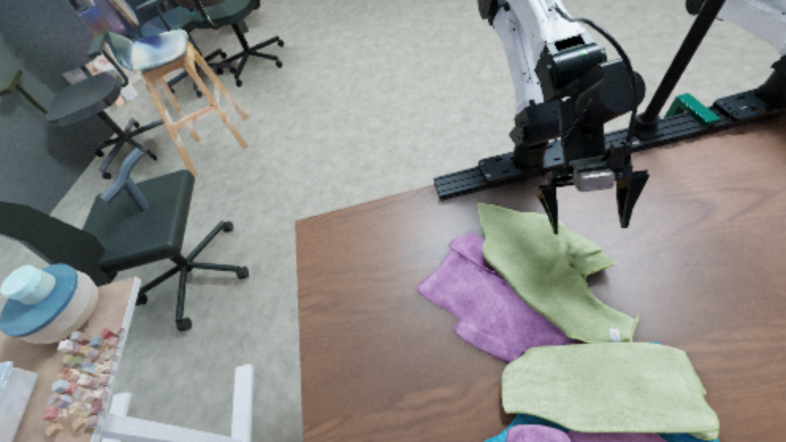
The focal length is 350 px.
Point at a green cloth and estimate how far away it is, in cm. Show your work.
Location: (639, 385)
Edge pixels: (609, 432), (614, 342)
Size in pixels = √((614 - 609)² + (432 - 342)²) = 90 px
Actual size ≈ 13.5 cm
Depth = focal length · actual size / size in pixels = 350 · 13.5 / 90 = 52.5 cm
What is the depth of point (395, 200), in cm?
83.4
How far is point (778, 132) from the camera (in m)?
0.70
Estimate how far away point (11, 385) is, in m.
0.73
